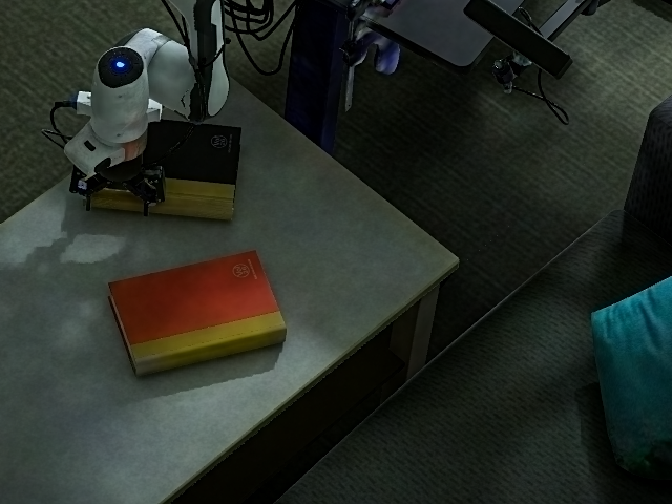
need distance the red book at (144,309) to the spot at (540,87)
Answer in m. No need to be exact. 0.7 m
How far away does the red book at (144,309) sit from the point where this was shot? Answer in m. No need to be exact. 3.9 m
Need depth of the spot at (112,44) from the camera. Answer in m. No need to be exact. 4.9 m
Do you think the spot at (144,224) or the spot at (544,142) is closer to the camera? the spot at (144,224)
Quick check: how far is the spot at (450,160) from the spot at (112,44)? Answer in m. No need to be exact. 0.7 m
